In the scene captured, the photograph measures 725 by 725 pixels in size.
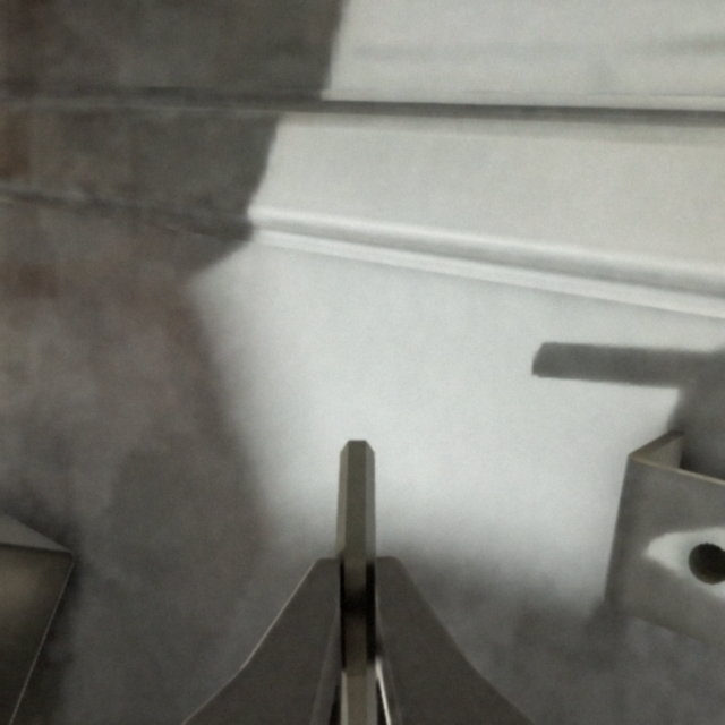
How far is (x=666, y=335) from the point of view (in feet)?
0.42

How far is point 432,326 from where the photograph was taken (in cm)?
15.1

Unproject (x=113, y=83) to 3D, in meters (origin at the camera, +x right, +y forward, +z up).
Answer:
(-0.059, 0.198, 0.066)

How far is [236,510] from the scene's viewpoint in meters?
0.18

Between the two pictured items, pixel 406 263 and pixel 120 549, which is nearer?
pixel 406 263

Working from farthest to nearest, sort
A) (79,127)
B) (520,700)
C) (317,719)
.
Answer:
(79,127)
(520,700)
(317,719)

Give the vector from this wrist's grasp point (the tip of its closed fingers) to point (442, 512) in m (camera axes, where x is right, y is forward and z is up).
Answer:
(0.015, 0.041, 0.004)

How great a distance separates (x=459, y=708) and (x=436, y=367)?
88mm

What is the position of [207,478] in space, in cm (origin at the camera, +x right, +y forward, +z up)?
(-3.5, 18.9, -2.6)

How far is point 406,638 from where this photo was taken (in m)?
0.08

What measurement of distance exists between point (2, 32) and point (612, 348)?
18.4 centimetres

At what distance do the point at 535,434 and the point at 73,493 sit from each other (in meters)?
0.13

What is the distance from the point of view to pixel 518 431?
0.469ft

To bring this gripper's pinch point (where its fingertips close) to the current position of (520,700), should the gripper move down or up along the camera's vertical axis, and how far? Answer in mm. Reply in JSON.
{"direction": "down", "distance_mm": 28}

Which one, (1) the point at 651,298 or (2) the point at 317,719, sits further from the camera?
(1) the point at 651,298

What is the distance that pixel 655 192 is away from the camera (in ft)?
0.39

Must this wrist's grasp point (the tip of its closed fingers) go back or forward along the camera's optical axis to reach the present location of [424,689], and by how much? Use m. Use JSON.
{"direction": "back", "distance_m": 0.041}

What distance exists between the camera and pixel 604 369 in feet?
0.44

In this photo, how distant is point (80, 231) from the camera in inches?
8.25

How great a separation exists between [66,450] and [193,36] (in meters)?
0.11

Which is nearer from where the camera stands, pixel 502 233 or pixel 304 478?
pixel 502 233

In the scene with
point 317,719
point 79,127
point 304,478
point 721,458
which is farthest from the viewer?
point 79,127

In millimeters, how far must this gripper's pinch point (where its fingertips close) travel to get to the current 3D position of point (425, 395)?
49

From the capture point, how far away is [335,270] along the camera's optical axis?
0.536ft

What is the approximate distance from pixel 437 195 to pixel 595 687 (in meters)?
0.09

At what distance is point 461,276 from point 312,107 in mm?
46

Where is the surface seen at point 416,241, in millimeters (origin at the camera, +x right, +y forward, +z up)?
(9, 145, 21)
